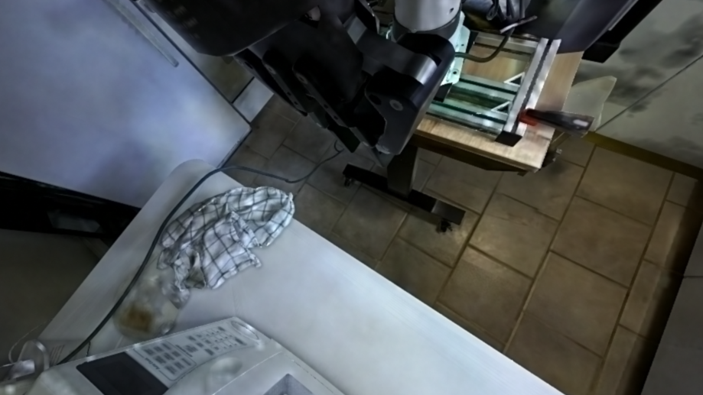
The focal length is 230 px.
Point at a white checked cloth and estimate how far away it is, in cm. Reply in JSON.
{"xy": [216, 244], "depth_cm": 55.0}
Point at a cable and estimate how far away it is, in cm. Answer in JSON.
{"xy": [129, 286], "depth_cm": 54.5}
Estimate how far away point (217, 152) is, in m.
1.402
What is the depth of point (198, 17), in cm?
6.8
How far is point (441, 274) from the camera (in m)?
1.127
